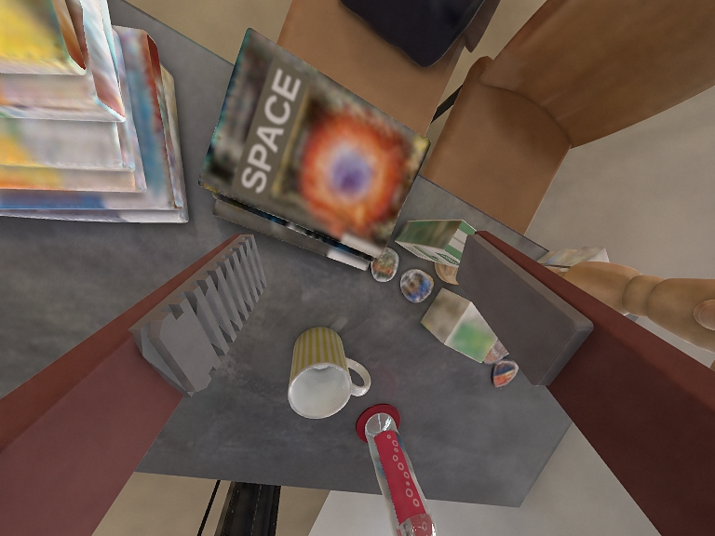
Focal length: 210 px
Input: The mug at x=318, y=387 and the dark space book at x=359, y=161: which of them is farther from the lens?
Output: I think the mug.
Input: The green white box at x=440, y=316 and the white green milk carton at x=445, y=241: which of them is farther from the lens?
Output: I think the green white box.
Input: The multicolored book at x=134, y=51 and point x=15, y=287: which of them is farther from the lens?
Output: I think point x=15, y=287.
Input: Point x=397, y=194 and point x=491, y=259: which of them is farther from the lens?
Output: I think point x=397, y=194.
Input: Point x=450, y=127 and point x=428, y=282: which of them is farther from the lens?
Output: I think point x=450, y=127.
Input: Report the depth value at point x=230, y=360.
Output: Its depth is about 32.9 cm.
